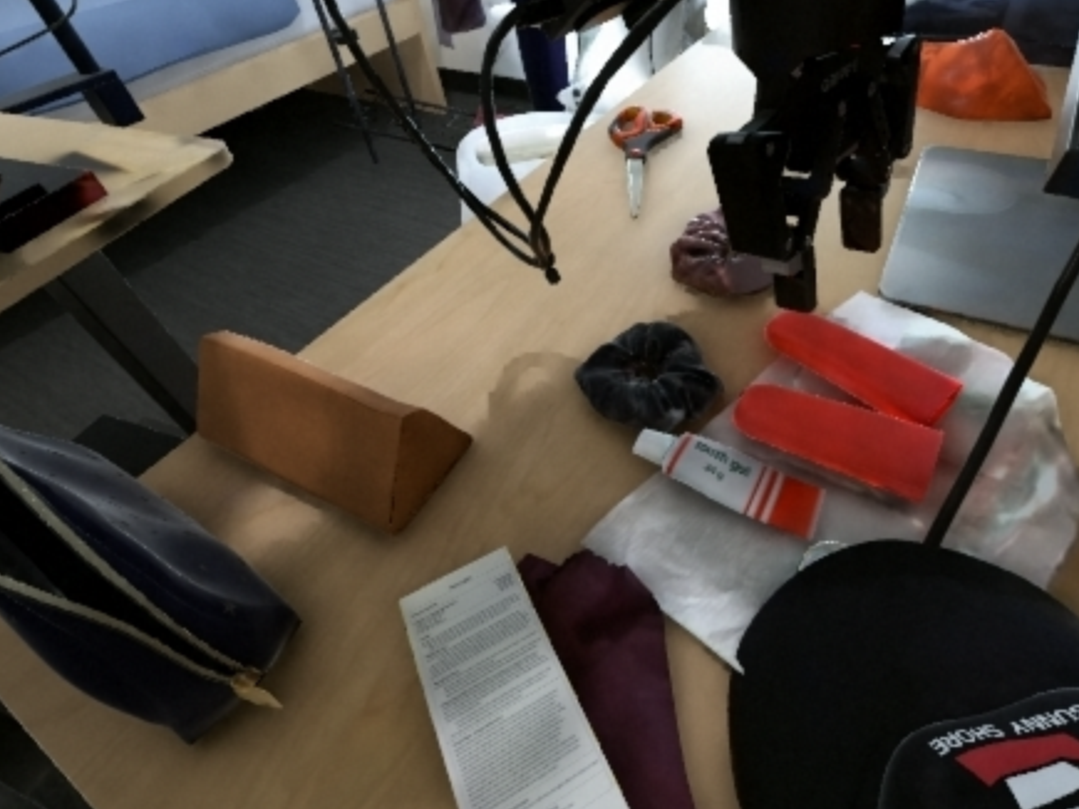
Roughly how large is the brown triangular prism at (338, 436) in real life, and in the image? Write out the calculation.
Real span ≈ 16.5 cm
Opposite edges: (198, 367), (439, 487)
Span in the image = √((439 - 198)² + (487 - 367)²) = 269 px
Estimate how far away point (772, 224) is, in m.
0.254
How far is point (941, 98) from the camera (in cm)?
60.3
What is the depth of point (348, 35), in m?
0.282
